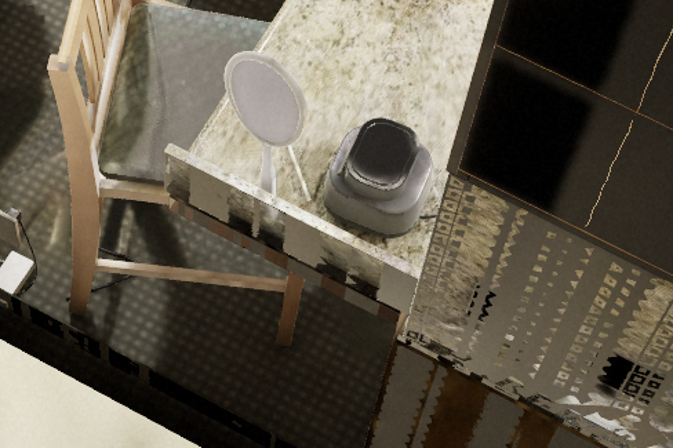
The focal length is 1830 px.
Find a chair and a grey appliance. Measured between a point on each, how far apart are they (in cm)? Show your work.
Chair: at (167, 95), depth ≈ 358.6 cm
Grey appliance: at (386, 175), depth ≈ 299.0 cm
Gap across the image ≈ 41.3 cm
Depth gap = 358.6 - 299.0 = 59.6 cm
Straight-line distance = √(gap across the image² + depth gap²) = √(41.3² + 59.6²) = 72.5 cm
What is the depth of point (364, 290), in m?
3.058
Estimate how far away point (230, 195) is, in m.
3.013
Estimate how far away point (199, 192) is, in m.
3.066
